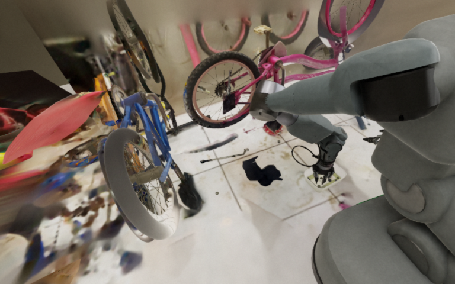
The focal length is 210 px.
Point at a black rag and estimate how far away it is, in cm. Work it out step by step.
Position in the image: (271, 176)
Opposite edges: (247, 177), (274, 165)
Size in pixels = √((274 - 247)² + (177 - 165)²) = 30 px
True size ≈ 17.1 cm
Distance = focal length × true size / size in pixels = 210 × 17.1 / 30 = 119.7 cm
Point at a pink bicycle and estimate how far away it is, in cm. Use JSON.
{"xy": [271, 63], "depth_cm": 110.1}
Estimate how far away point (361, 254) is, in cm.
58.9
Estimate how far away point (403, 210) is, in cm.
54.6
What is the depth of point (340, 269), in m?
0.584
